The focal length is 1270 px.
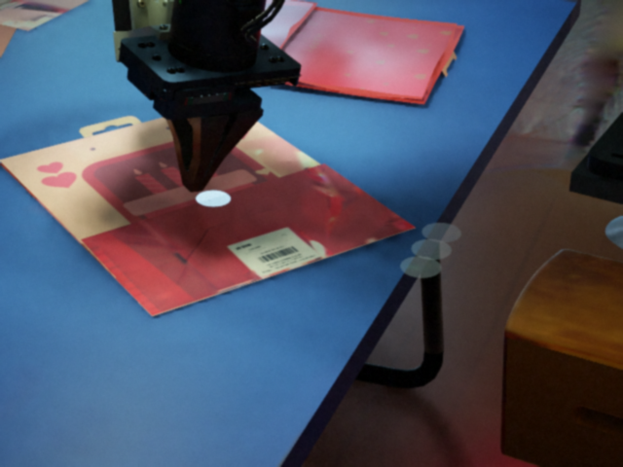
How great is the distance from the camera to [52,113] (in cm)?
99.8

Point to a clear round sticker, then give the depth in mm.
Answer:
(204, 199), 867 mm

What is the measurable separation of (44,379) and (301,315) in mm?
155

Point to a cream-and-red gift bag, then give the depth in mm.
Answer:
(266, 220), 848 mm

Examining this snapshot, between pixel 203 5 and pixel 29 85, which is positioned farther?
pixel 29 85

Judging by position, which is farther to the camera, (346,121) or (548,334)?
(346,121)

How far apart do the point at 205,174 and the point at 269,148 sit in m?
0.104

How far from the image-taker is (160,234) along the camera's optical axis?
82.9 centimetres

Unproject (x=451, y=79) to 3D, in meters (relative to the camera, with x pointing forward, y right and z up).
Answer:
(1.060, 0.116, 0.128)

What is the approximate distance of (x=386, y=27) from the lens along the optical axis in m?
1.149

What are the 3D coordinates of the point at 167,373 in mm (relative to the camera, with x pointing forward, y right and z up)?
(706, -80, -78)

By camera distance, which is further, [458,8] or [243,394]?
[458,8]

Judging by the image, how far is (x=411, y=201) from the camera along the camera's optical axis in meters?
0.877

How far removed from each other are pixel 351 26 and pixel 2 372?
0.555 metres

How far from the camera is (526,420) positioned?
0.696m

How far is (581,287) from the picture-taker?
2.268ft

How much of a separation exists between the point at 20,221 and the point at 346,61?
346mm

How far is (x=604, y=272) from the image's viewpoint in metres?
0.701

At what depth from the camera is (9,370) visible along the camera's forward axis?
708 mm
